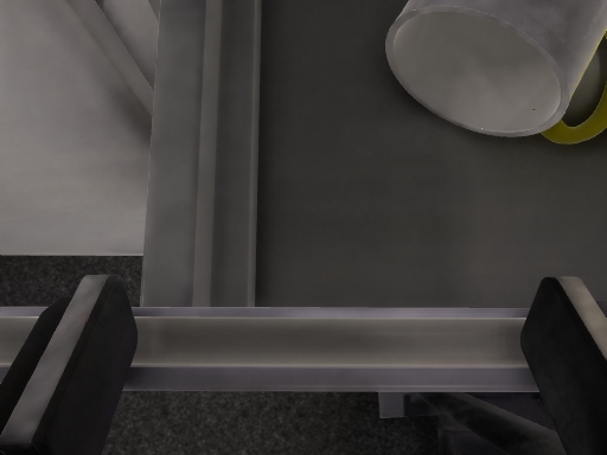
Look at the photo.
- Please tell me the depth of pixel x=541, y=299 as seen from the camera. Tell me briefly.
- Pixel x=541, y=299 sits 4.0 inches from the camera.
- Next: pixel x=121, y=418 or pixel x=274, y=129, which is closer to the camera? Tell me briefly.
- In the comparison between pixel x=121, y=418 and pixel x=274, y=129, the closer to the camera is pixel x=274, y=129.
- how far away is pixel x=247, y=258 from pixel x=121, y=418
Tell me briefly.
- The real-world distance between pixel x=121, y=418 and pixel x=247, y=258 is approximately 31.9 inches.
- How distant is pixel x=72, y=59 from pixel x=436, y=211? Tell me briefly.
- A straight line from pixel x=436, y=211 to pixel x=72, y=59 would be 7.2 inches long.
